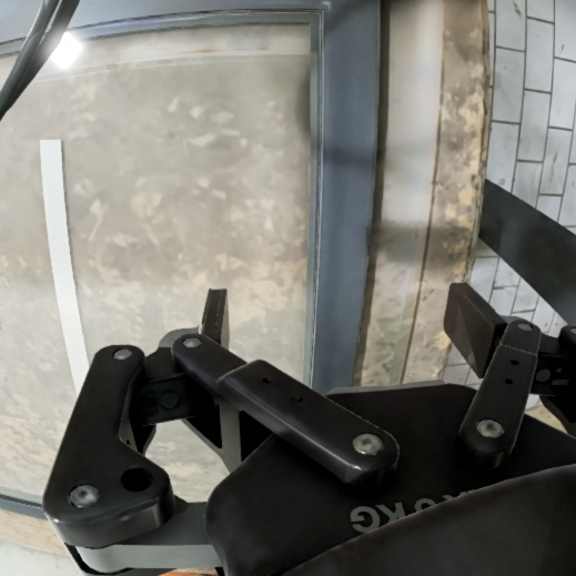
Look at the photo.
Measured from the camera, is the surface at (447, 143) farther than the surface at (515, 0)? Return a boolean. False
What is the distance between the camera and the surface at (309, 437)? 7.6 cm.
Is the gap between the camera and the surface at (320, 447) smaller than 5.8 cm? Return a boolean. False
